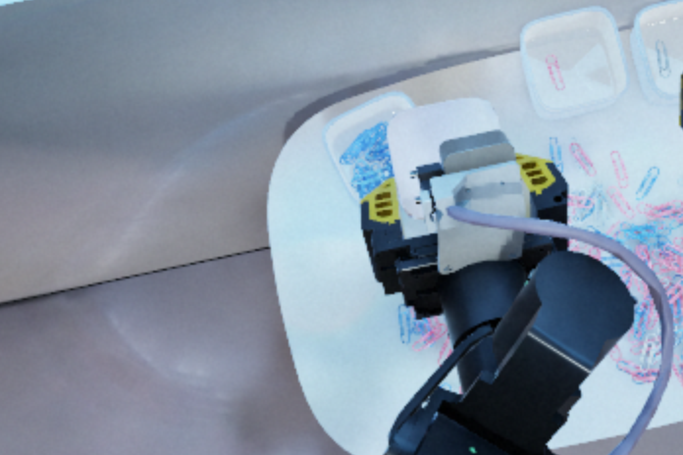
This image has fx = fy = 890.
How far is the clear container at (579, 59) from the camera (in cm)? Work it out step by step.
Physical size ≈ 7.8 cm
Edges: (562, 13), (586, 112)
Size in pixels = √((586 − 562)² + (112 − 13)²) = 102 px
Distance from the camera = focal length × physical size / size in pixels = 890 × 7.8 / 102 = 68.1 cm
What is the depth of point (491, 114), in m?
0.628
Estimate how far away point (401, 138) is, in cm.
62.5
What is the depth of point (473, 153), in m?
0.505
